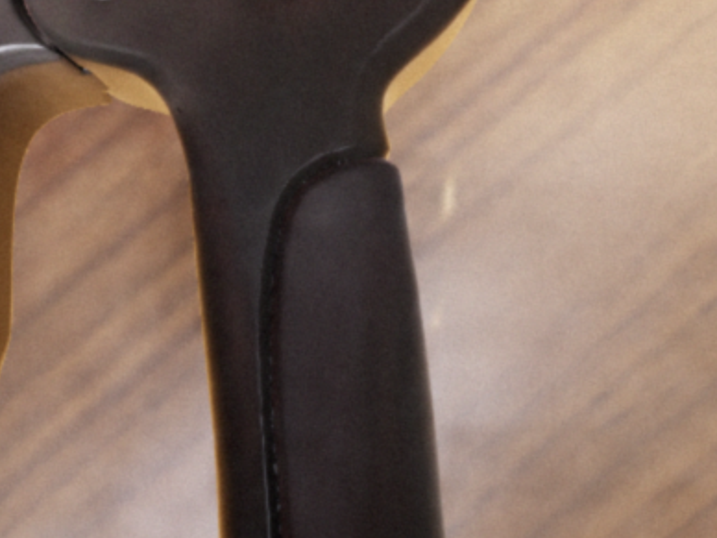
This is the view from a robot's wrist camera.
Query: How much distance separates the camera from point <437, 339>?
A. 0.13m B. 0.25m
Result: A
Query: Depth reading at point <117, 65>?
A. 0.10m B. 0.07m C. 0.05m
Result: B
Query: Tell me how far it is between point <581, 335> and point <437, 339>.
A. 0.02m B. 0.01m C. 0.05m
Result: A
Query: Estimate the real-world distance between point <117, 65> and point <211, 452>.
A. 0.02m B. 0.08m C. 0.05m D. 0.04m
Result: B
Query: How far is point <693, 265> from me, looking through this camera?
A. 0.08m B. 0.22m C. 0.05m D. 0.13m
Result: D
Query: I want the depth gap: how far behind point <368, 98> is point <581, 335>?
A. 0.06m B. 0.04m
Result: A
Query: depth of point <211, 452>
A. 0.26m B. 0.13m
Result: B
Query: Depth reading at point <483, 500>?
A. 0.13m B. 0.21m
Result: A
